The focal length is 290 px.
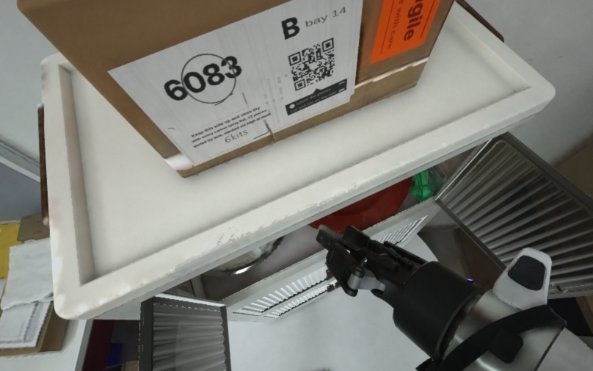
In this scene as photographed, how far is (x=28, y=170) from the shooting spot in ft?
2.814

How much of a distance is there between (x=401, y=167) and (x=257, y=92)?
135 millimetres

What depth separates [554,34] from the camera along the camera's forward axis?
1.751 feet

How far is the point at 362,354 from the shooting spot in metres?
0.889

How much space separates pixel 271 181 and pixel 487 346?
0.665 ft

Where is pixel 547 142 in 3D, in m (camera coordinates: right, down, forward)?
(0.826, -0.140, 0.892)

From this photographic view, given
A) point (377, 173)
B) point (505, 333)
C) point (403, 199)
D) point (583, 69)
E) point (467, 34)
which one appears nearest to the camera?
point (505, 333)

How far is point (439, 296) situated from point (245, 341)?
0.860 metres

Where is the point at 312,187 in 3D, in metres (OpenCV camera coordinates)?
(0.014, 0.001, 0.244)

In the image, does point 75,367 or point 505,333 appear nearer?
point 505,333

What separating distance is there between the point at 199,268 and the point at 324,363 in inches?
32.04

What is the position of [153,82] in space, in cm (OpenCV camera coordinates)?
(-8.3, -6.0, 17.4)

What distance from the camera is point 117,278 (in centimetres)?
22.8

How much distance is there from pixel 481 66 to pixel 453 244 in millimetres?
1673

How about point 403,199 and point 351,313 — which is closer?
point 403,199

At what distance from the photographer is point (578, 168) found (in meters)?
0.901

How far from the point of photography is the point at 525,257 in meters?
0.232

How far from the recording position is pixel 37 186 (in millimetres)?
941

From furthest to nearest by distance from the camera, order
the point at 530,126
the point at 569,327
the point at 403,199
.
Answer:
1. the point at 569,327
2. the point at 530,126
3. the point at 403,199

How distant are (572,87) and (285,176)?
837 millimetres

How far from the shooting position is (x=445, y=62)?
12.06 inches

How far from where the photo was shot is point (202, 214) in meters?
0.258

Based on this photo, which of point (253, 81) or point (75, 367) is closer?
point (253, 81)
